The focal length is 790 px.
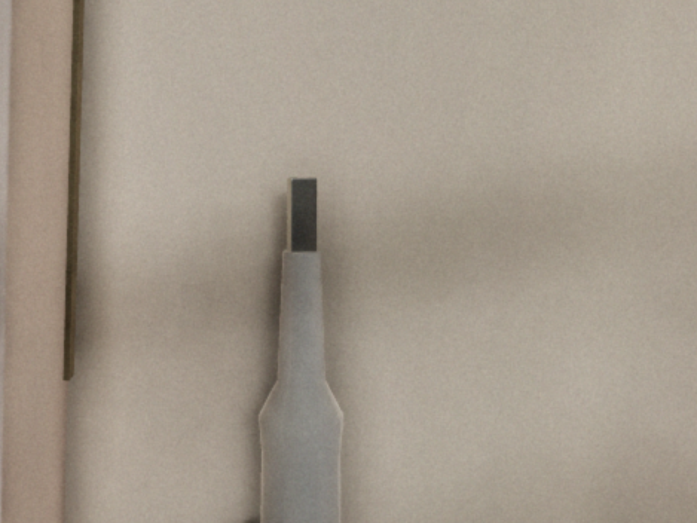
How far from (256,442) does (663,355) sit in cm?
4.7

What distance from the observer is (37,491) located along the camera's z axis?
79 mm

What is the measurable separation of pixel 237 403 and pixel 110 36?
4.4 cm

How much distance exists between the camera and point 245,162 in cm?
8.9

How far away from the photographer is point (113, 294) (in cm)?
9.0

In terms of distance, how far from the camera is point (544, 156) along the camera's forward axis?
0.295 ft

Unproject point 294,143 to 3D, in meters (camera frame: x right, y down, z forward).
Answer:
(-0.006, -0.013, 0.089)

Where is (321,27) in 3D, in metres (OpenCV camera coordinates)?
(-0.003, -0.026, 0.087)

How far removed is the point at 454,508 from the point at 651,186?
4.3 cm

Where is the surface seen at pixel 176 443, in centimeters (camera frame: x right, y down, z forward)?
(-2.0, 2.1, 9.3)

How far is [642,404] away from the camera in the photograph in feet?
0.308

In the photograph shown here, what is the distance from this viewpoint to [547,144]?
0.090 meters

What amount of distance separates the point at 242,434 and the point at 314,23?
1.88 inches

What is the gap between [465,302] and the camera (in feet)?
0.301

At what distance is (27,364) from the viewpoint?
0.072m

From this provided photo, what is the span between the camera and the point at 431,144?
89 mm
